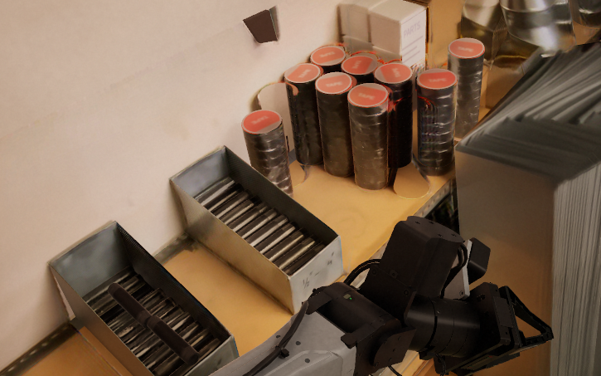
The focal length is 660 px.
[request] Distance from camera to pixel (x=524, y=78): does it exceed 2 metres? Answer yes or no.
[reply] no
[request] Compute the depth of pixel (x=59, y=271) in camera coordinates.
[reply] 0.980 metres
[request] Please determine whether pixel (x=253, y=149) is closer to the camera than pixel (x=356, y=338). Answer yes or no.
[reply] no
